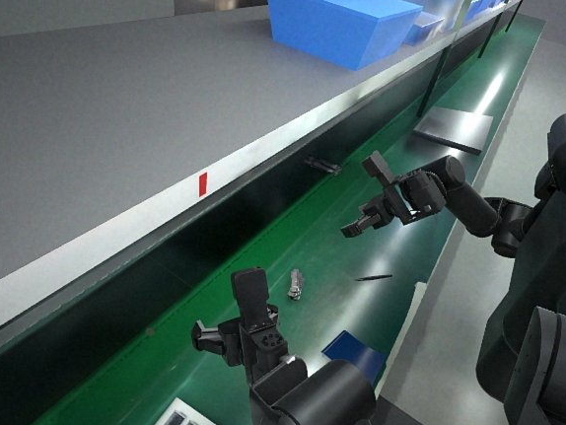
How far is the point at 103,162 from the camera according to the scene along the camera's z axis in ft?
1.680

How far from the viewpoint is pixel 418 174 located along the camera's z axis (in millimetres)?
743

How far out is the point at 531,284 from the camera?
0.437 metres

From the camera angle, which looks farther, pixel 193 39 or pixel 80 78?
pixel 193 39

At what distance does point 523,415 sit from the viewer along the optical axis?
0.992 feet

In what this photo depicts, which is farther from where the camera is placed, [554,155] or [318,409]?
[554,155]

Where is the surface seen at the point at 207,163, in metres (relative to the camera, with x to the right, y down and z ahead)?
(-0.113, -0.074, 0.549)

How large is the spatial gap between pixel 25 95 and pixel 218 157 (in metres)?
0.349

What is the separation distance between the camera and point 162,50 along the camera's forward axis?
2.866ft

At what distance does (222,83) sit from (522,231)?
0.757 meters

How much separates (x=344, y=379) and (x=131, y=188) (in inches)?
13.85

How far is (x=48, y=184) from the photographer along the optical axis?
0.461 meters

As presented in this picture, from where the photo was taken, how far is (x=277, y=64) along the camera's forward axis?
0.932 meters

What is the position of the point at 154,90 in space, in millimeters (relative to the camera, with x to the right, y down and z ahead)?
(-247, -236, 707)

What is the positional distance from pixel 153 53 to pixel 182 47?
91 mm

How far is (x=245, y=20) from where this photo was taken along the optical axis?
1210 millimetres

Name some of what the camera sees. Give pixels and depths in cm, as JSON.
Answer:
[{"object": "flat rectangular slab", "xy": [463, 127], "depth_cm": 191.2}]

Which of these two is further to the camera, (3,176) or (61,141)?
(61,141)
